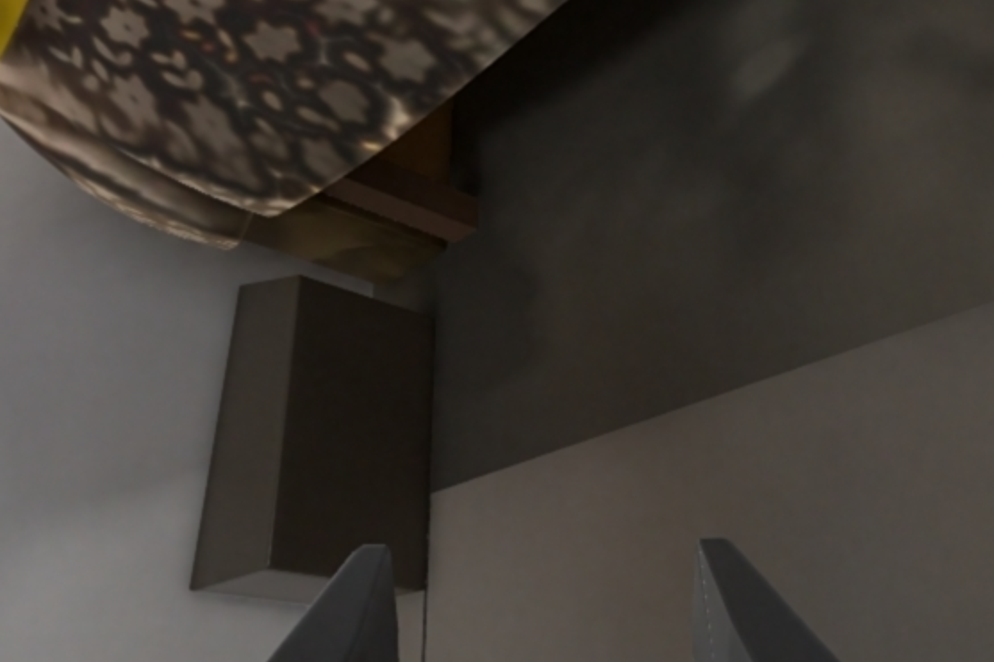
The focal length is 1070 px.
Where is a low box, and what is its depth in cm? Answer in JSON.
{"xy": [331, 400], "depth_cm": 90.8}
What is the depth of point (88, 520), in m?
0.87
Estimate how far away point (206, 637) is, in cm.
90.0
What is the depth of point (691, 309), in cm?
76.9
